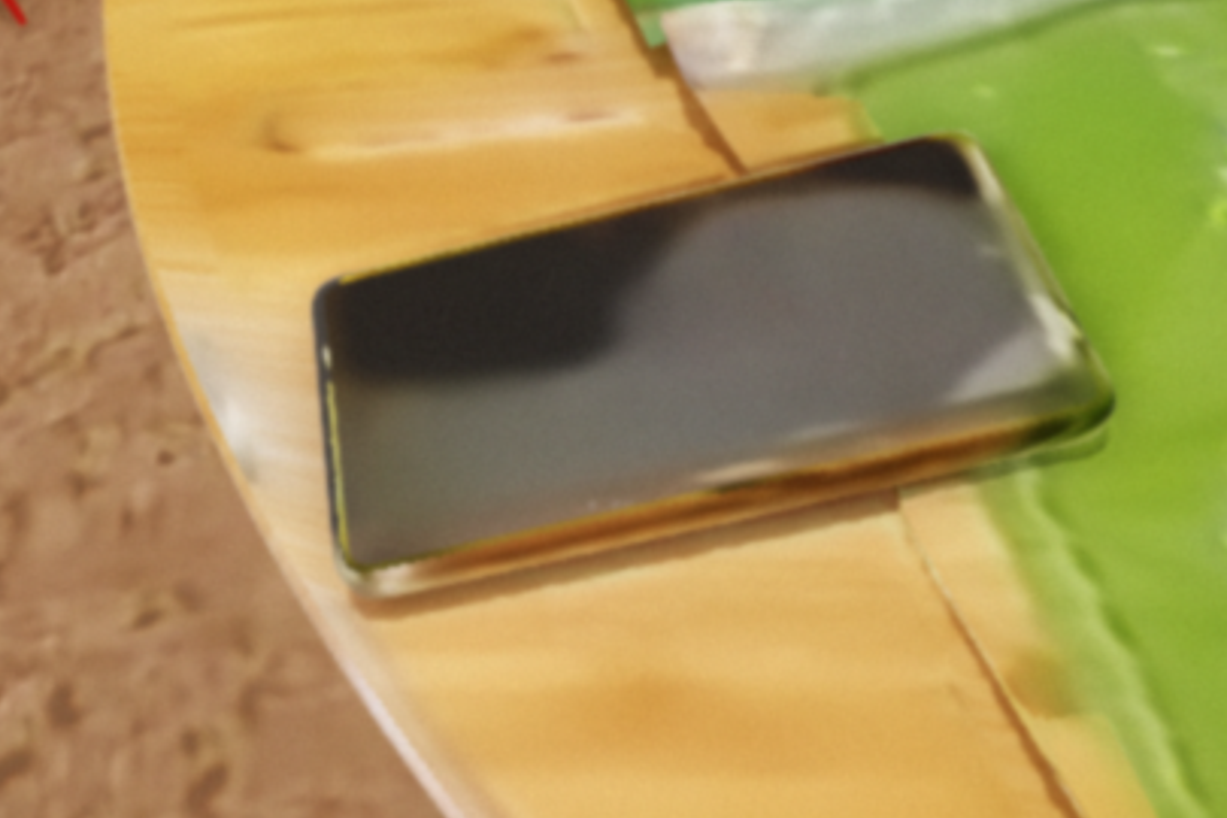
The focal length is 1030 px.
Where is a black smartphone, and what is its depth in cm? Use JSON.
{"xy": [816, 340], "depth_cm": 21.3}
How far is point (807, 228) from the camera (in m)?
0.227
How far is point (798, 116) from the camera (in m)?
0.248
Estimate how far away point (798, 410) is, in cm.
20.6
